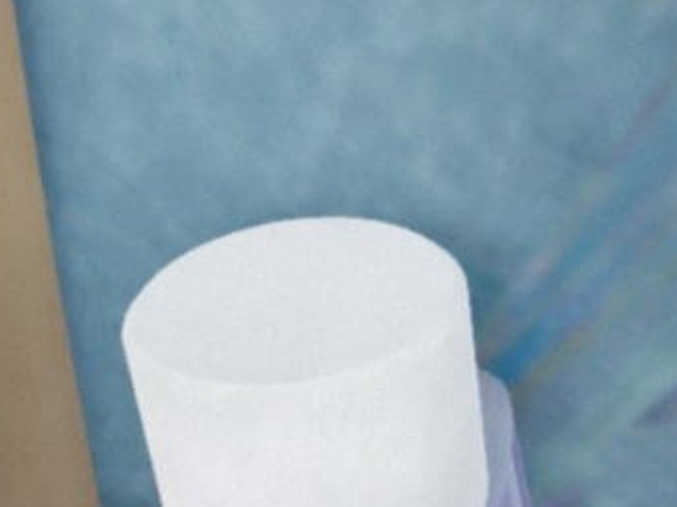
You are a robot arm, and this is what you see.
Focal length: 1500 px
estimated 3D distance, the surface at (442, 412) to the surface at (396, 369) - 0.01 metres.
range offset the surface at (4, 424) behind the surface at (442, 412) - 0.03 metres.
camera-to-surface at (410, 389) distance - 0.13 metres.
